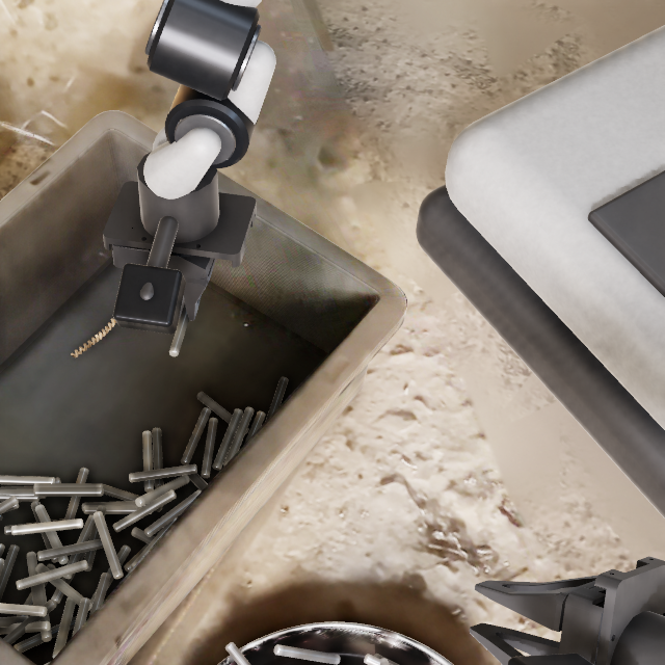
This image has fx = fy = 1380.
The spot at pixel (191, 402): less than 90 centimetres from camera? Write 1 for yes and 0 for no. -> 0
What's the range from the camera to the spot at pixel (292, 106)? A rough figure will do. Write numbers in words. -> One hundred thirty-five centimetres.
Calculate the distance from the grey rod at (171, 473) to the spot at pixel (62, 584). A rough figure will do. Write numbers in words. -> Twelve centimetres.
